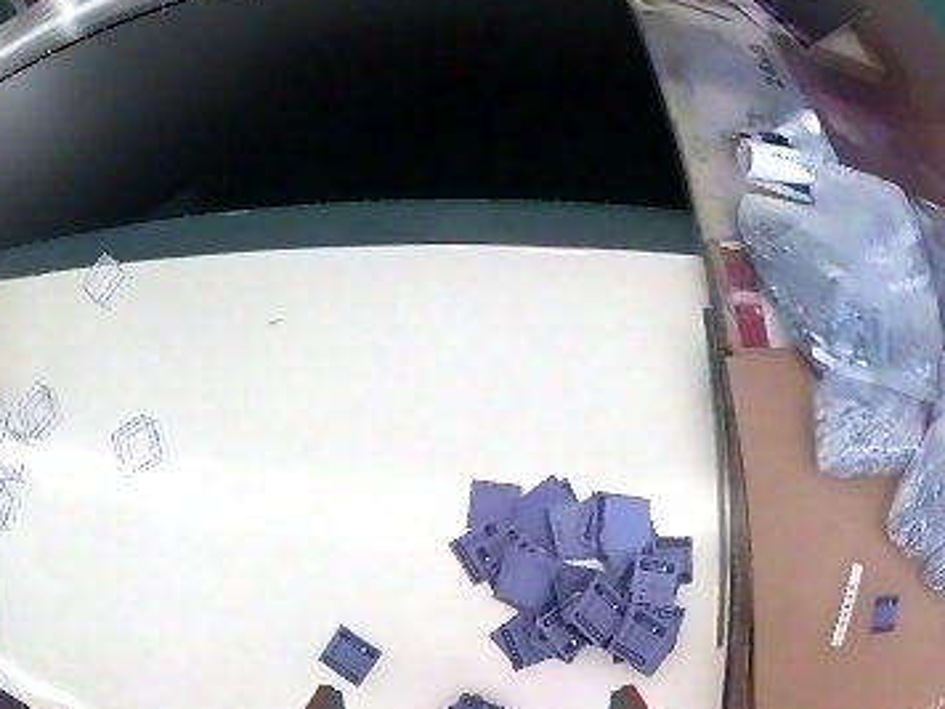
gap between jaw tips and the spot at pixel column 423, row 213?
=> 32.2 centimetres
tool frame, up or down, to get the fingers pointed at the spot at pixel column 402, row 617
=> down
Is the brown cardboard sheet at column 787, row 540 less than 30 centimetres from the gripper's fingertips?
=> yep
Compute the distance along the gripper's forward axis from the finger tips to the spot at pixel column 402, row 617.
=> 14.6 centimetres
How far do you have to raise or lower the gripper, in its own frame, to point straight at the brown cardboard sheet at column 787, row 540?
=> down: 1.1 centimetres
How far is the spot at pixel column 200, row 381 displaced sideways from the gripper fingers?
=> left: 20.6 centimetres
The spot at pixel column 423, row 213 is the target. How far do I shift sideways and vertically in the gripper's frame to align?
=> left: 4.1 centimetres; up: 22.2 centimetres
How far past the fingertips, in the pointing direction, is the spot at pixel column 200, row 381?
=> 19.2 centimetres
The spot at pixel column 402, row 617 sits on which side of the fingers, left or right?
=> left
